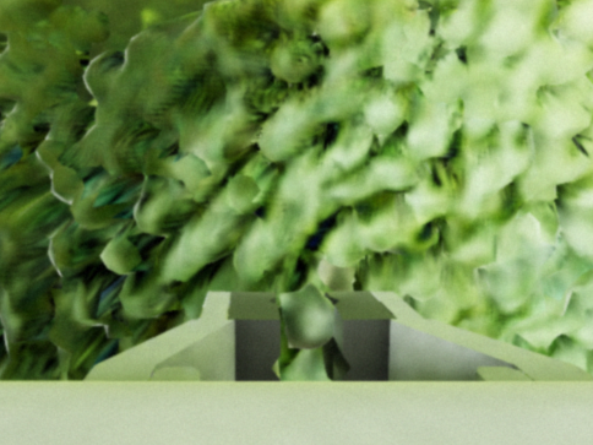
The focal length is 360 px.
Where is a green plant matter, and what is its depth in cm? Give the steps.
Position in the image: (298, 309)
Edge pixels: (303, 288), (315, 347)
Apparent size = √((315 - 303)² + (347 - 288)²) = 60 px
True size ≈ 1.2 cm
Depth = focal length × true size / apparent size = 360 × 1.2 / 60 = 7.2 cm
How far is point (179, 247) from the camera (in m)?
0.10
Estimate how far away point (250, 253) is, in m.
0.10
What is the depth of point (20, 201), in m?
0.10
